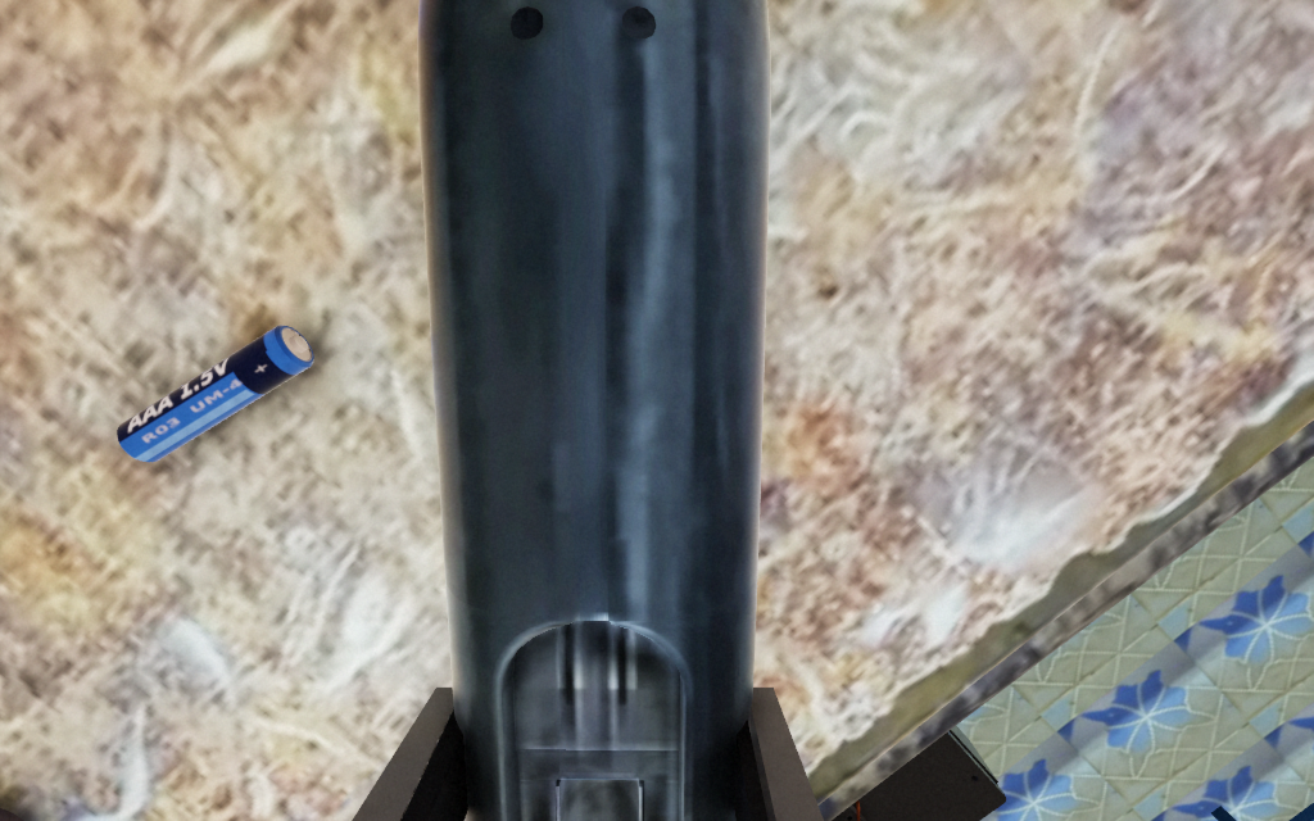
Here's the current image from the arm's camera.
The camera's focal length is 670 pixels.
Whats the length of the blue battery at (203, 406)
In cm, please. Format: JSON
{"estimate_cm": 4}
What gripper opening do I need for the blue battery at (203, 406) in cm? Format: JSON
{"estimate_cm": 1}
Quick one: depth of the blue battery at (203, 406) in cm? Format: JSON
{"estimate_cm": 14}
